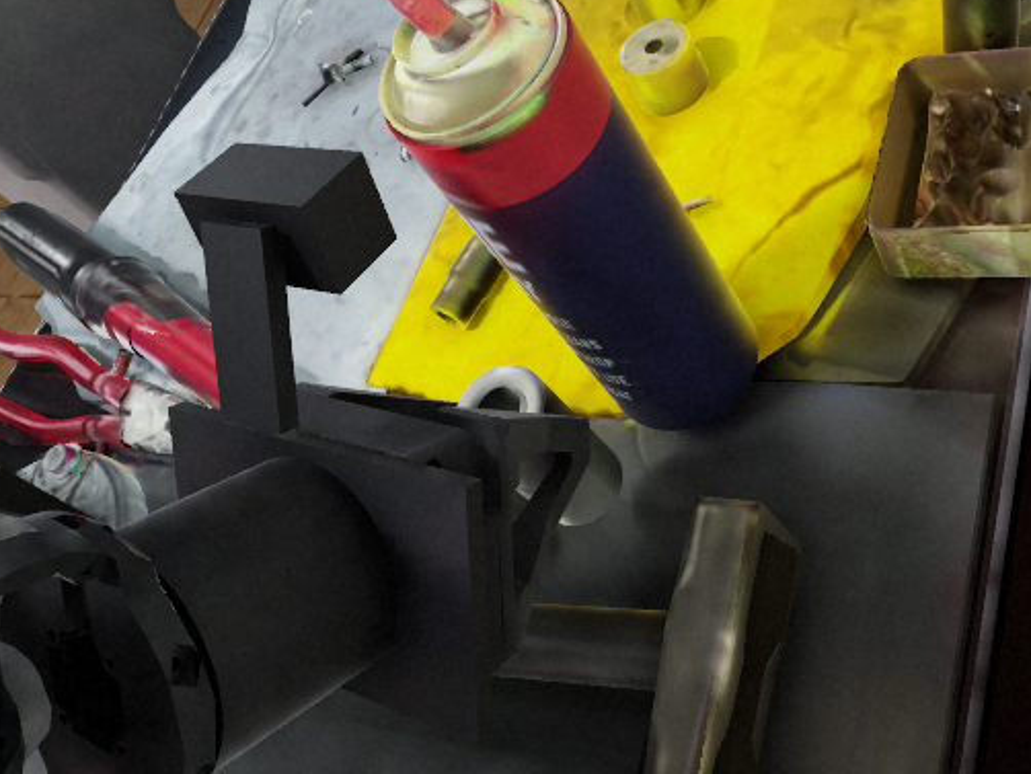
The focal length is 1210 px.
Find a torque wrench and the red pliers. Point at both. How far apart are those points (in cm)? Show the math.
Torque wrench: pixel (70, 269), depth ≈ 59.3 cm
Red pliers: pixel (146, 421), depth ≈ 54.8 cm
Gap across the image ≈ 8.6 cm
Depth gap = 59.3 - 54.8 = 4.5 cm
Total distance = √(gap across the image² + depth gap²) = √(8.6² + 4.5²) = 9.7 cm
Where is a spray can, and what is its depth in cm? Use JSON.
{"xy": [553, 136], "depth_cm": 31.5}
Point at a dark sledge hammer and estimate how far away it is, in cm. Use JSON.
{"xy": [689, 653], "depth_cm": 34.1}
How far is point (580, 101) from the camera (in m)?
0.318
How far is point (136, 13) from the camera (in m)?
0.886
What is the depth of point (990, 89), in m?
0.444
